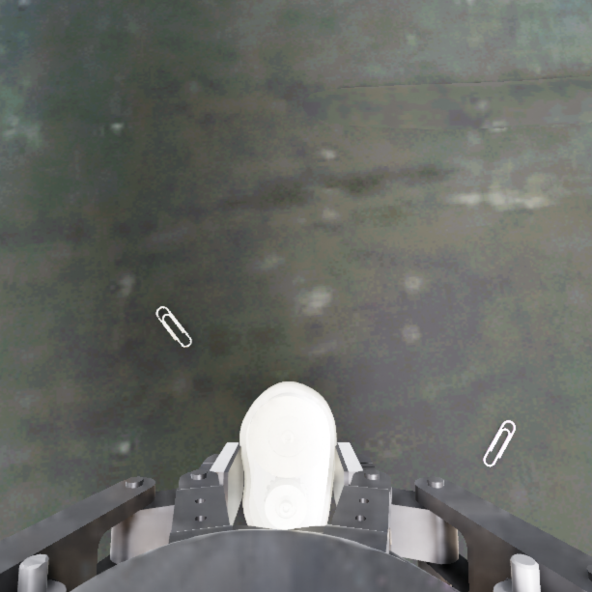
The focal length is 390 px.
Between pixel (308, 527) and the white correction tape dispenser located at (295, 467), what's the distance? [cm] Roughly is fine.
6 centimetres

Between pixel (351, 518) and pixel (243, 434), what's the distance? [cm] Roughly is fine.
8 centimetres

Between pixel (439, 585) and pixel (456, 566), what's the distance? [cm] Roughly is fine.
9 centimetres

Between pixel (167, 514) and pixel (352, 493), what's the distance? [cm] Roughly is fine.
6 centimetres

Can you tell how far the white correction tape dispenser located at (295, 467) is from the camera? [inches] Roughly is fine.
6 inches

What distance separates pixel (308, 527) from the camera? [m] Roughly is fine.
0.10 metres

